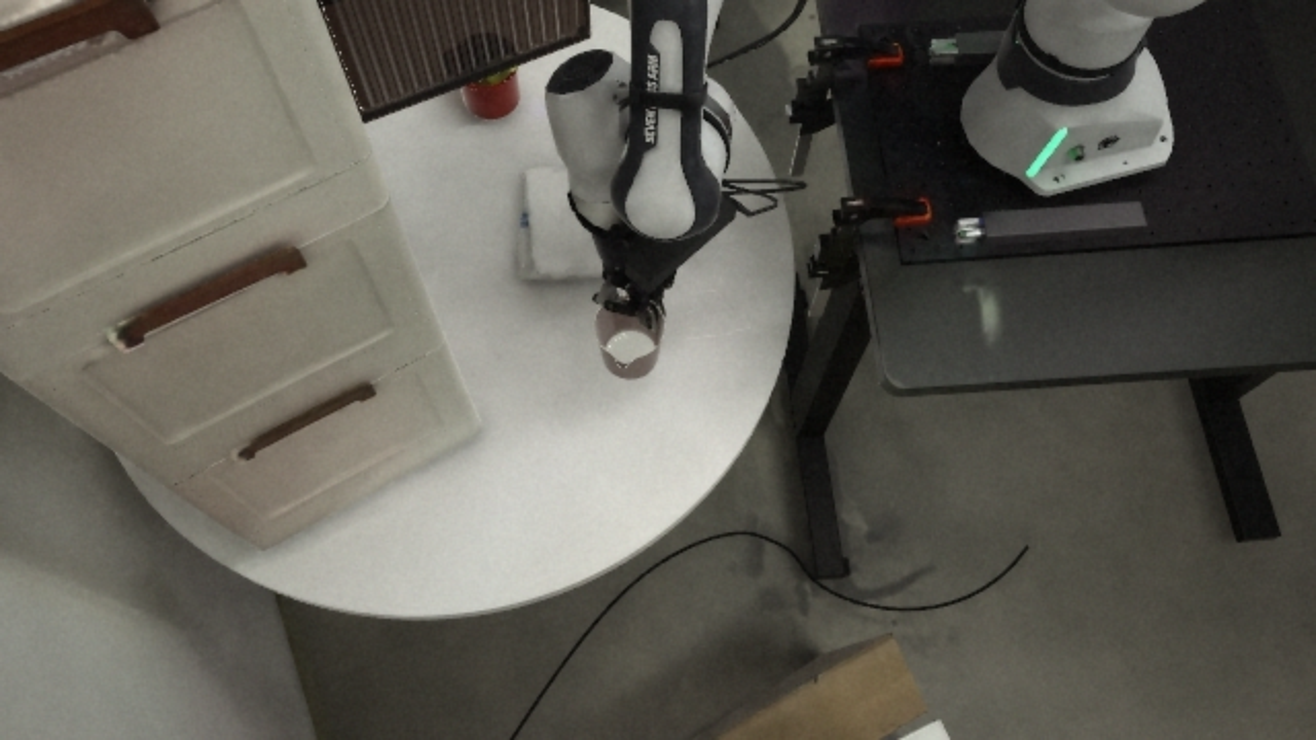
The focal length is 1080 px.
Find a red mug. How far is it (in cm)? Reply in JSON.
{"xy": [498, 105], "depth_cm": 145.2}
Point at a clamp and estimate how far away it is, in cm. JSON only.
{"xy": [829, 274], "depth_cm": 124.2}
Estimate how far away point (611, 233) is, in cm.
110.0
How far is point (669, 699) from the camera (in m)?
1.915
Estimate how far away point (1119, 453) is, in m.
2.101
